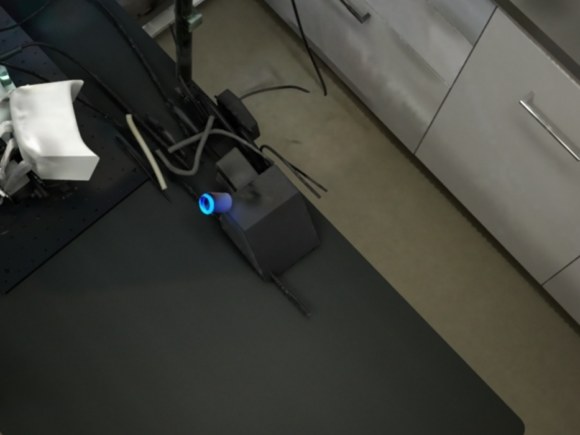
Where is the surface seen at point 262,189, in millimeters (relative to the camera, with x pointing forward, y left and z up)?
(1577, 42, 43)

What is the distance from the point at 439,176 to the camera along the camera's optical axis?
263.9cm

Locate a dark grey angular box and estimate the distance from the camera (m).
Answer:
(257,215), 1.561 m

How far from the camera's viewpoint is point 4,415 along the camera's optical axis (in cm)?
153.0

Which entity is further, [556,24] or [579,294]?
[579,294]

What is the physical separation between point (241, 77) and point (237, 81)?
0.059ft

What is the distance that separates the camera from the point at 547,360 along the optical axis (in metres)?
2.628

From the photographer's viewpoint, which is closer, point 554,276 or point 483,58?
point 483,58

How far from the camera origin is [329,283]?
5.405 ft

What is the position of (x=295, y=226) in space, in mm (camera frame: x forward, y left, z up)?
(1609, -9, -14)

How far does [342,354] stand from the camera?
63.46 inches

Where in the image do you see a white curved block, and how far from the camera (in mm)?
(56,151), 1476 mm

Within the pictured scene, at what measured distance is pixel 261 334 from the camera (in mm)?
1609

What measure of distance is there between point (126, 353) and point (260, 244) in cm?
26.7

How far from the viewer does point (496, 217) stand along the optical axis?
253.7cm

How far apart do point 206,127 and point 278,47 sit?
1248 millimetres

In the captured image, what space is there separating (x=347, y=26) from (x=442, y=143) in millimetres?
368

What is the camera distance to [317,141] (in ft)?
9.049

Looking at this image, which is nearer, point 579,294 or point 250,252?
point 250,252
